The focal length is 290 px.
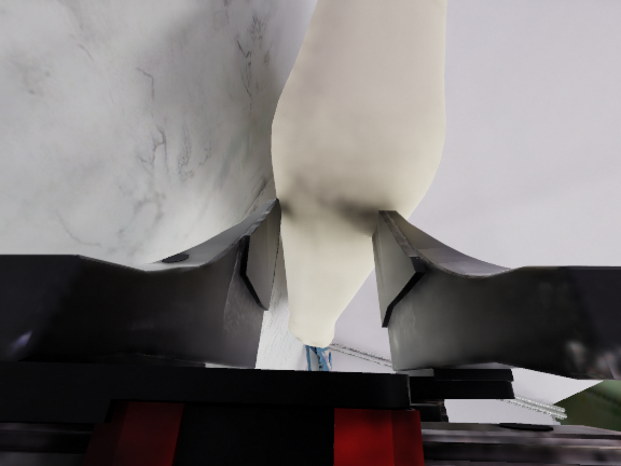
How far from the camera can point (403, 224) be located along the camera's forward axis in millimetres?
103

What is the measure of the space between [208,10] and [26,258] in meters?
0.210

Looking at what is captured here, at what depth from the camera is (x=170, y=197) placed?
0.193 metres

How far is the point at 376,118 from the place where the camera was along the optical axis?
0.330 feet

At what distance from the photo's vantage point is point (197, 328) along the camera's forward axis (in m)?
0.069

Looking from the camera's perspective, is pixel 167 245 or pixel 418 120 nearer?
pixel 418 120

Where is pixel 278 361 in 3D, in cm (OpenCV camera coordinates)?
(-6.4, 27.1, 60.4)

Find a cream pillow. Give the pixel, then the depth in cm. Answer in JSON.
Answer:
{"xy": [388, 55], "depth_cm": 11.4}

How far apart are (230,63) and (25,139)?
0.149 metres

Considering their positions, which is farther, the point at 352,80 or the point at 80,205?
the point at 80,205

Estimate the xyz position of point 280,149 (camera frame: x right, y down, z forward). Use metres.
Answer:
(-0.011, -0.033, 0.114)

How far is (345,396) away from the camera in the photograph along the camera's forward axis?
0.027m

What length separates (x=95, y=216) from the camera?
147 millimetres

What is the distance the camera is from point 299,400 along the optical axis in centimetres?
2.7

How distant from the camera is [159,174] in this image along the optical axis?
179 mm

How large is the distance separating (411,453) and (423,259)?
5.6 cm

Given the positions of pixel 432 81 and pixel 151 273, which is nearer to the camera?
pixel 151 273

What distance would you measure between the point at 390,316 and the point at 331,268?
7.8cm
